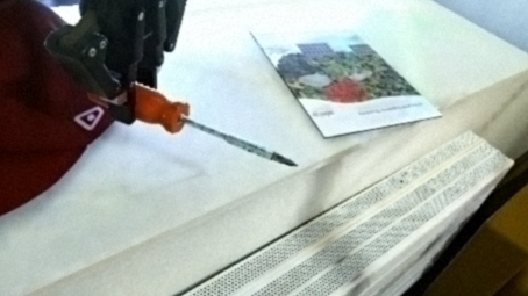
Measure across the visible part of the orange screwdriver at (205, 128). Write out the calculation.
True size ≈ 14.3 cm
Edges: (136, 100), (297, 165)
Size in the image = √((297 - 136)² + (165 - 100)²) = 174 px
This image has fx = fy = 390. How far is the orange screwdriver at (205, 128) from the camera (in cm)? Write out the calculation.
Distance from the camera = focal length × true size / size in the image = 390 × 14.3 / 174 = 32.1 cm
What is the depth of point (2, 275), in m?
0.311
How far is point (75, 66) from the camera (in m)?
0.250
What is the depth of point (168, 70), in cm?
56.4
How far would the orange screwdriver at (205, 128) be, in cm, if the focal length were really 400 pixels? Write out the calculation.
Distance from the camera = focal length × true size / size in the image = 400 × 14.3 / 174 = 32.9 cm
